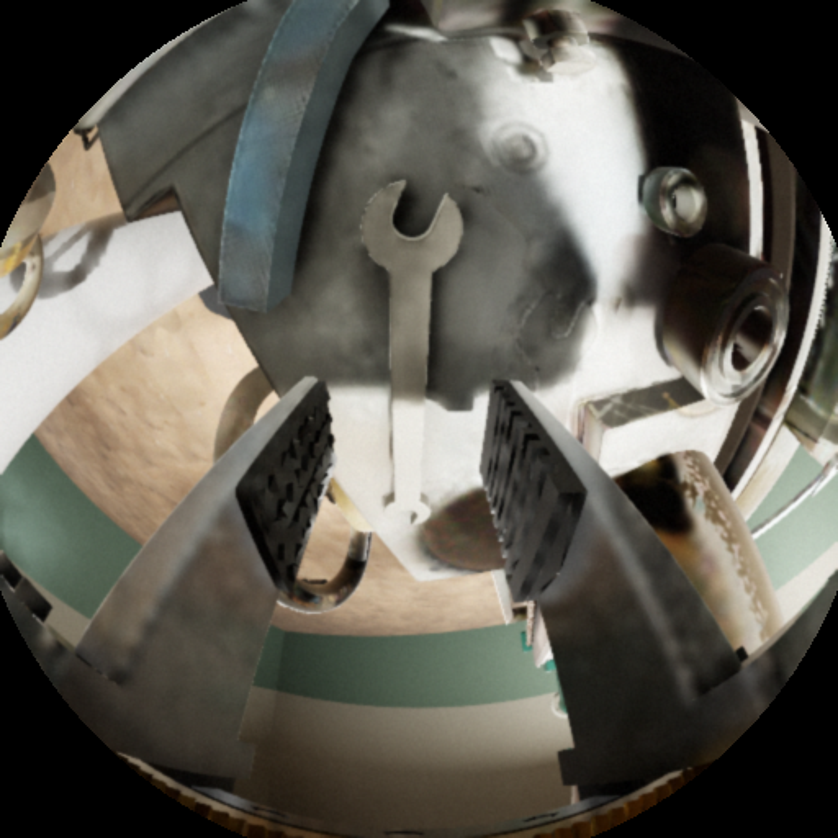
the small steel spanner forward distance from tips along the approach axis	7 mm
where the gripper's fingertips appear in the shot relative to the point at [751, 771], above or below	Above
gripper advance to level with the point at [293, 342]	18 mm
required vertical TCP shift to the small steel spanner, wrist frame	Up: 40 mm
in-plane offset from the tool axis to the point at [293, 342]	Left: 33 mm; up: 17 mm
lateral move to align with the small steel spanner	Right: 5 mm
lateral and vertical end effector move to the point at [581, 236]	Right: 43 mm; up: 47 mm
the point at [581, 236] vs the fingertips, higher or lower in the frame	Higher
